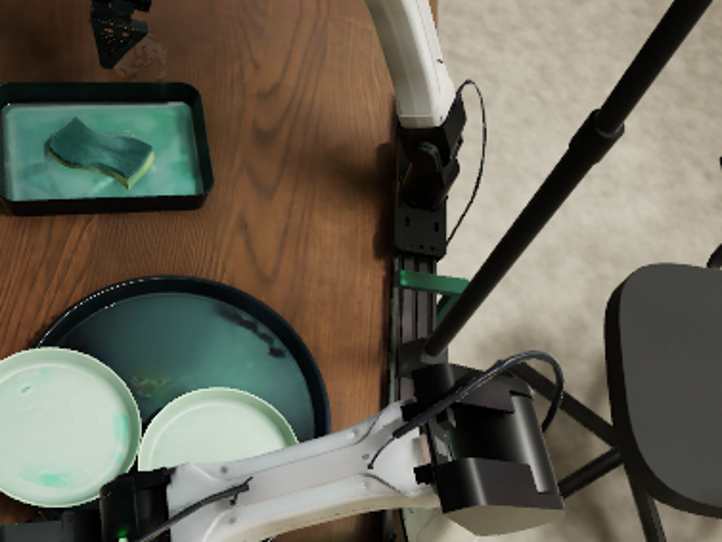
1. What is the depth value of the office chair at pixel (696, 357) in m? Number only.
1.50
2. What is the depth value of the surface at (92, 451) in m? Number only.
0.87
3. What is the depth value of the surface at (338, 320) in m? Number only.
1.05
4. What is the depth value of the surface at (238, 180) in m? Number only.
1.12
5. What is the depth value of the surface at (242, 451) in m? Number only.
0.92
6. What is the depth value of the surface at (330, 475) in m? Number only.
0.49
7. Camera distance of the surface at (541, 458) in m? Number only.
0.53
